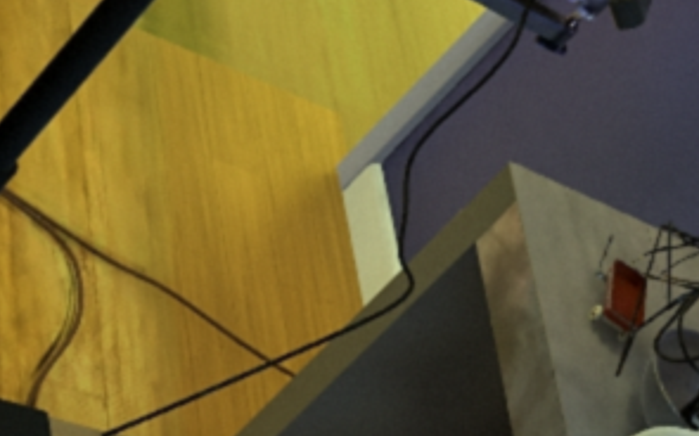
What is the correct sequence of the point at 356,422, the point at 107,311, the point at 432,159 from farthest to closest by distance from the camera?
the point at 432,159 > the point at 107,311 > the point at 356,422

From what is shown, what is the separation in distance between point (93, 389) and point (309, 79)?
100.2 centimetres

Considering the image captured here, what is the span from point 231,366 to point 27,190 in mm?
391

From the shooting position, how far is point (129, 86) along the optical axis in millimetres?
4242

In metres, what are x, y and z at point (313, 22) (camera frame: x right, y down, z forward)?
(-0.062, -0.339, 4.699)

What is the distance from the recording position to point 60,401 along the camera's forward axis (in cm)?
368.2

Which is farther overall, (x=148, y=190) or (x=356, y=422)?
(x=148, y=190)

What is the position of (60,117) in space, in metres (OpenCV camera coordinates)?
(-0.435, -0.152, 4.084)

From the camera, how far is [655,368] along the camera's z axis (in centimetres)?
303.8

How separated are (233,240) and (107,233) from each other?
0.826ft

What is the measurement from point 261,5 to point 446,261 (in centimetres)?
139.8

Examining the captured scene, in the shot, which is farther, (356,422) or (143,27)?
(143,27)

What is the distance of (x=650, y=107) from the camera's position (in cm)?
384.1

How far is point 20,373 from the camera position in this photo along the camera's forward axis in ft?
12.037

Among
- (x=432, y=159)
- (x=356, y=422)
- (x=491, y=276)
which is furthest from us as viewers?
(x=432, y=159)

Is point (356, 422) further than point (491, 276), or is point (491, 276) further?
point (356, 422)

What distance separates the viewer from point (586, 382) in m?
3.078

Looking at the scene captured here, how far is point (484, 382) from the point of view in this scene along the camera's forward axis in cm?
348.2

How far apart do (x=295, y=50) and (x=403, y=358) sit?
50.12 inches

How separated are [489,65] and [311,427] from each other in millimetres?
916

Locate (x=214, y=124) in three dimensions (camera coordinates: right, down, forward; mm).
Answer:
(-216, -149, 4320)

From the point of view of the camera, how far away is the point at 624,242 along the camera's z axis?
10.918 ft

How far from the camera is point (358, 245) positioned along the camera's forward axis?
4.329m
